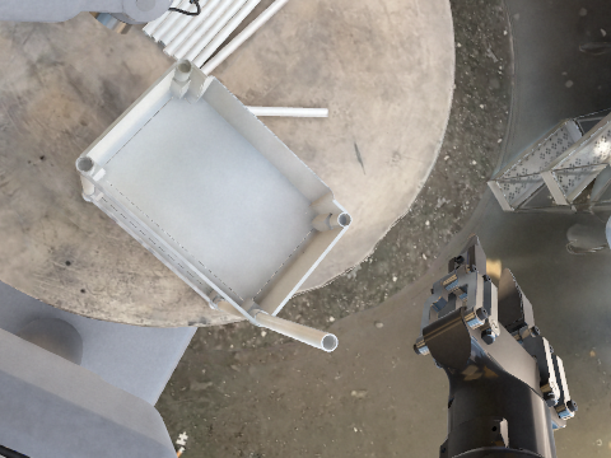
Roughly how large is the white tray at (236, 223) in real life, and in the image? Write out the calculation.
True size ~ 27.7 cm
Edges: (127, 108), (313, 270)
Apparent size = sqrt((313 - 127)**2 + (270 - 108)**2) = 247 px
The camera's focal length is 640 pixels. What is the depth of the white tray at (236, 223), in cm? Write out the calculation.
Depth = focal length * true size / apparent size = 640 * 27.7 / 247 = 71.8 cm
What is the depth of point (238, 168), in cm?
79.6
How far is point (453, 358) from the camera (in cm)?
31.5
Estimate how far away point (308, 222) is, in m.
0.824
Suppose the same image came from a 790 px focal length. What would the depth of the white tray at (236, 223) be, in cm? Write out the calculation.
Depth = focal length * true size / apparent size = 790 * 27.7 / 247 = 88.6 cm
